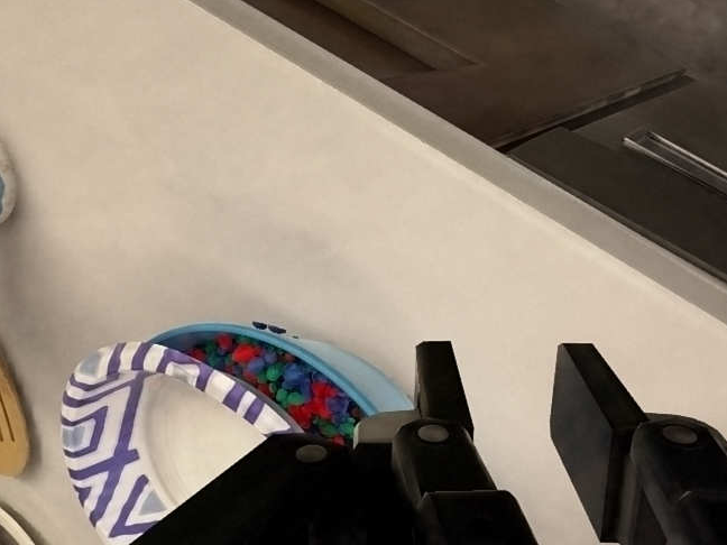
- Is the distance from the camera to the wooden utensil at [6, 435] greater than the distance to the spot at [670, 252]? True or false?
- true
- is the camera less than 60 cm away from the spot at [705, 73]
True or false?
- false
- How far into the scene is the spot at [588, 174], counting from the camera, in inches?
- 15.0 in
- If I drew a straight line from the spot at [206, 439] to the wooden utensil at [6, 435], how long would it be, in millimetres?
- 216 mm
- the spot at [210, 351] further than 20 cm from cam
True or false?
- true
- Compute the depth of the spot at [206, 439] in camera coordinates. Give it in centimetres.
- 36.4 cm
